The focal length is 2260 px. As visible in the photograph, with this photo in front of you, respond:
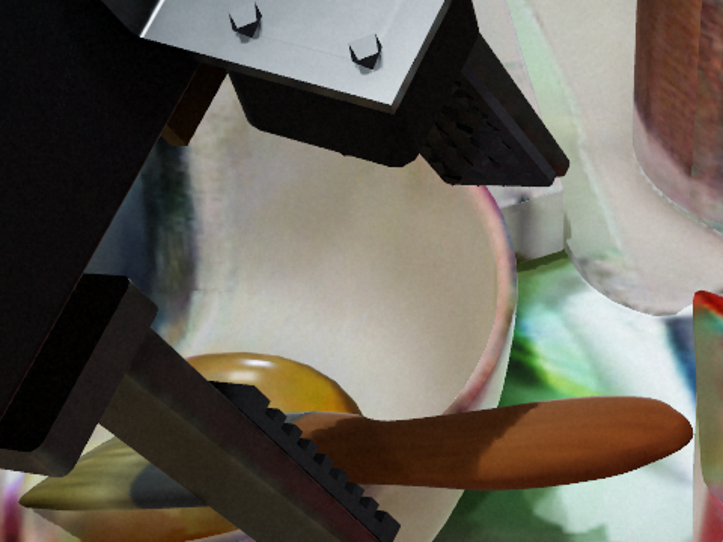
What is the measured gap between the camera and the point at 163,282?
0.53 meters

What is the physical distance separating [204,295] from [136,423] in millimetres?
220

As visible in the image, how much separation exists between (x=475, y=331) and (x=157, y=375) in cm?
18.7

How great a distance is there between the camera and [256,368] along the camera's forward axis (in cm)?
51.2

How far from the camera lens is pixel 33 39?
264 millimetres

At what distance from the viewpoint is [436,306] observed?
494 millimetres

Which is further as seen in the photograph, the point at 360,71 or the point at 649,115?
the point at 649,115

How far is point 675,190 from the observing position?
1.886 feet

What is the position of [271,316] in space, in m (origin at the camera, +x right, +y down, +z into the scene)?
(-0.021, 0.011, 0.525)

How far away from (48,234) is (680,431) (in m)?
0.12

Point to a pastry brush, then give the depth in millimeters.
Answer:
(505, 462), 357 millimeters

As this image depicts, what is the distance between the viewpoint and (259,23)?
10.57 inches

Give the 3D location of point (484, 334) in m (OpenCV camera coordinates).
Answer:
(0.025, 0.013, 0.466)

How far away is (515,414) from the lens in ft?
1.23

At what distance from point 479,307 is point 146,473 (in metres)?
0.08

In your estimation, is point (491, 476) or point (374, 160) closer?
point (374, 160)

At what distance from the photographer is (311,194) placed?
0.52 m

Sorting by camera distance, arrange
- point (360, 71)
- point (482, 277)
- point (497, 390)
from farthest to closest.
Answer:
point (482, 277) → point (497, 390) → point (360, 71)
